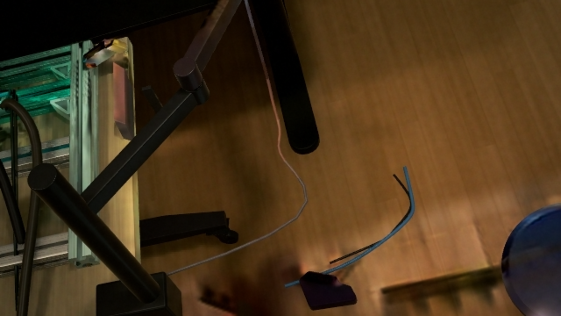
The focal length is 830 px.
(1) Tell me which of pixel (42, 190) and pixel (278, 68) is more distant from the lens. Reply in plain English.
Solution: It's pixel (278, 68).
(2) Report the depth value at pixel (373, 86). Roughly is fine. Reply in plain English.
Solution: Its depth is about 2.3 m.
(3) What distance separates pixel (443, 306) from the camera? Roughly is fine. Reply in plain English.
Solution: Approximately 2.0 m.
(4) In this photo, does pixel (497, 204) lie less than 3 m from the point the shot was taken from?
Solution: Yes
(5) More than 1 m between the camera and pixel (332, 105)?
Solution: Yes
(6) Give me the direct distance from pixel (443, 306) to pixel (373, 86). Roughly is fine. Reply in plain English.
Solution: ~0.7 m
